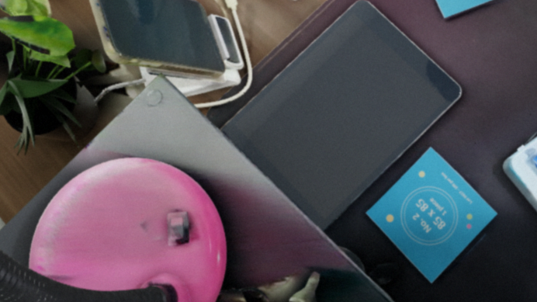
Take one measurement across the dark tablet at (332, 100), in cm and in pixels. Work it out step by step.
Physical size ≈ 13.9 cm
Edges: (293, 60), (393, 162)
Apparent size = √((393 - 293)² + (162 - 60)²) = 143 px
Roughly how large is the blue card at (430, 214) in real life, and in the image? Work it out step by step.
Physical size ≈ 8.8 cm
Edges: (398, 248), (465, 180)
Apparent size = √((465 - 398)² + (248 - 180)²) = 95 px
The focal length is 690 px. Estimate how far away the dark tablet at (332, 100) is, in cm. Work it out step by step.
Distance from the camera = focal length · physical size / apparent size = 690 · 13.9 / 143 = 67.1 cm
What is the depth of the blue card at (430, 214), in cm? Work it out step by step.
Distance from the camera = focal length · physical size / apparent size = 690 · 8.8 / 95 = 63.9 cm
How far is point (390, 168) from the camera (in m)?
0.652
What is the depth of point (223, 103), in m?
0.684
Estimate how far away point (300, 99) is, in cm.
66.9
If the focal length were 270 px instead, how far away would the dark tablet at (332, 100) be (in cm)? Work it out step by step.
Distance from the camera = focal length · physical size / apparent size = 270 · 13.9 / 143 = 26.2 cm
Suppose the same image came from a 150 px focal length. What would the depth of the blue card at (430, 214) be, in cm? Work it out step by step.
Distance from the camera = focal length · physical size / apparent size = 150 · 8.8 / 95 = 13.9 cm
